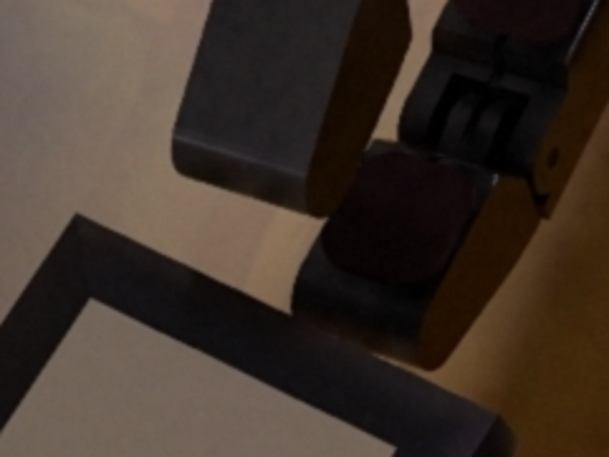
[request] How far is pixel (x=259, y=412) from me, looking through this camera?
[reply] Approx. 920 mm.
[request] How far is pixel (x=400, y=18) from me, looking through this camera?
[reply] Approx. 916 mm.
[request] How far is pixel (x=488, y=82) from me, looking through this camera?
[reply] Approx. 1002 mm.
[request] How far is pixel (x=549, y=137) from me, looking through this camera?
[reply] Approx. 992 mm.
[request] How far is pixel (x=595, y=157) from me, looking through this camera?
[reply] Approx. 1131 mm.
